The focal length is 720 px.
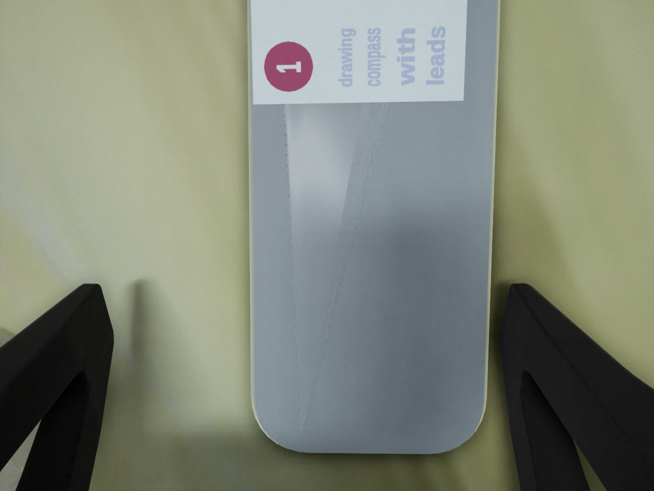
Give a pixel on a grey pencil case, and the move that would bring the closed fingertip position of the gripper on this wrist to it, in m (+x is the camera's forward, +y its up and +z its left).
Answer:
(396,243), offset (-0.002, 0.012, -0.016)

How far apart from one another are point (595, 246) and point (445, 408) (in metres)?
0.045

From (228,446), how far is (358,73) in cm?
8.0

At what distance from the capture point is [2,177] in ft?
0.468

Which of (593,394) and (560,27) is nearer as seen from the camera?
(593,394)

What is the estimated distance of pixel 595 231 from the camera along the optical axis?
14.2 cm

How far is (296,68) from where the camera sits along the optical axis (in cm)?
12.2

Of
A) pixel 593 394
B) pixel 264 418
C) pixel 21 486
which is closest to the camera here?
pixel 593 394

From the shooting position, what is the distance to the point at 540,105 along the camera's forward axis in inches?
5.48

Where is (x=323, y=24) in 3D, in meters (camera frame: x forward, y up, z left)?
(0.121, 0.037, 0.001)

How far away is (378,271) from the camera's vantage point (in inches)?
4.98

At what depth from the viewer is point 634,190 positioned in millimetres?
141

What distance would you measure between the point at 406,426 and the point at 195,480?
0.049 m

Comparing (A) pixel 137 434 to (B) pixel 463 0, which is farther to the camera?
(A) pixel 137 434

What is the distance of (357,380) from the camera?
0.129 metres

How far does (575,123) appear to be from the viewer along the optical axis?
140 millimetres

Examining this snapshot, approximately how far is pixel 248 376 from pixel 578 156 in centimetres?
7.9

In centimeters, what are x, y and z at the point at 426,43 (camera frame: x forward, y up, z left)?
(12.1, 3.4, -1.7)
